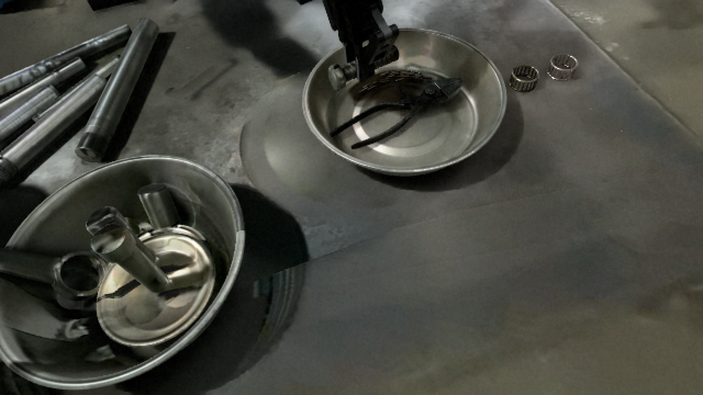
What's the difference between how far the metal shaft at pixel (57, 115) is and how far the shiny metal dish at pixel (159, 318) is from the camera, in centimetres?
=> around 16.7 cm
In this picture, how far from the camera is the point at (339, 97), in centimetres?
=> around 57.5 cm
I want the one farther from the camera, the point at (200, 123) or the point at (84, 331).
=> the point at (200, 123)
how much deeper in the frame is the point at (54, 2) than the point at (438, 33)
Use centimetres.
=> around 20.0 cm
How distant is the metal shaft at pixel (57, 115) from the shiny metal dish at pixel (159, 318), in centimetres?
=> around 34.1 cm
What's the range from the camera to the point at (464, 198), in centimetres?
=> around 47.9 cm
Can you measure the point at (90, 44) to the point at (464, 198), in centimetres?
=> around 58.8 cm
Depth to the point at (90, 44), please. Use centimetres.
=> around 65.3 cm
